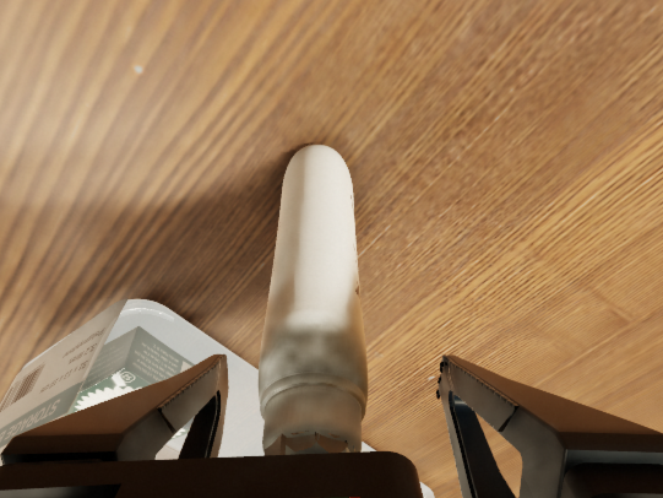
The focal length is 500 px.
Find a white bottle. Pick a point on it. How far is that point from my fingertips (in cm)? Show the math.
Where the fingertips would meet: pixel (335, 373), depth ≈ 16.4 cm
White bottle: pixel (322, 342), depth ≈ 12.9 cm
Forward = object depth - fingertip depth = 12.9 - 16.4 = -3.5 cm
Right of the fingertips ≈ -0.4 cm
Down from the fingertips ≈ -1.9 cm
Distance = sqrt(forward^2 + right^2 + down^2) = sqrt((-3.5)^2 + (-0.4)^2 + (-1.9)^2) = 4.0 cm
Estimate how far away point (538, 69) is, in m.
0.18
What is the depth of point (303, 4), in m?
0.17
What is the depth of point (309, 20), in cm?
17.2
